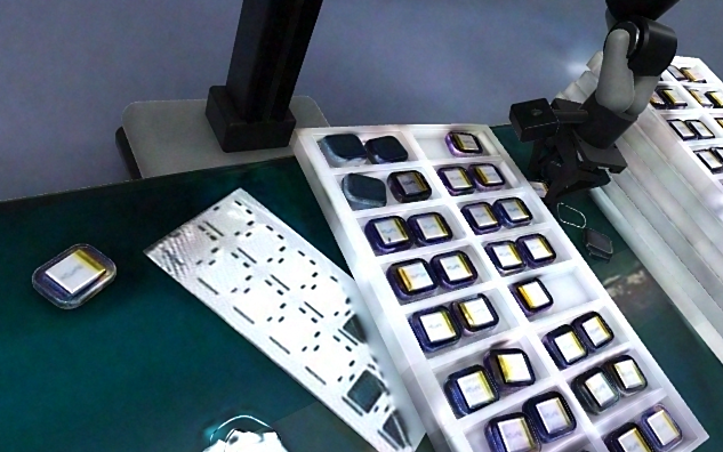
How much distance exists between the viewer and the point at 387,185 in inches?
22.49

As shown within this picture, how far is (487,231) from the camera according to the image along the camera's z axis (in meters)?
0.572

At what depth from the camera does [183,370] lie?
39.7 cm

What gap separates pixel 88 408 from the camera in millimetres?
363

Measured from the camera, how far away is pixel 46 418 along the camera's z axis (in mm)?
352

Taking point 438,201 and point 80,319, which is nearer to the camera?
point 80,319

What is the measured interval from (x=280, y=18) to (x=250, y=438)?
30.43 inches

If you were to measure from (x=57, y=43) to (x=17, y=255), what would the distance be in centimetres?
130.0

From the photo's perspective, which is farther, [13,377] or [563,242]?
[563,242]

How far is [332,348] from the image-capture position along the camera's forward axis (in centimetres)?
44.5

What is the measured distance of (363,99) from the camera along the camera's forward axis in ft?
5.889

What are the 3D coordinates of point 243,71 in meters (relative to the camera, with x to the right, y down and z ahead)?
(-0.229, -0.308, 1.072)

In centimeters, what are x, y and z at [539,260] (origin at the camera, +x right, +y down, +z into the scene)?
(20.1, 3.9, 57.5)

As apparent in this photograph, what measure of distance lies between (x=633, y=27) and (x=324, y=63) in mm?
1437

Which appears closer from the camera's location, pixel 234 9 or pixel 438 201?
pixel 438 201

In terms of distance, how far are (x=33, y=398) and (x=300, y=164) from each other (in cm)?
30.6

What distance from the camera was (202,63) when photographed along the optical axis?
1626 millimetres
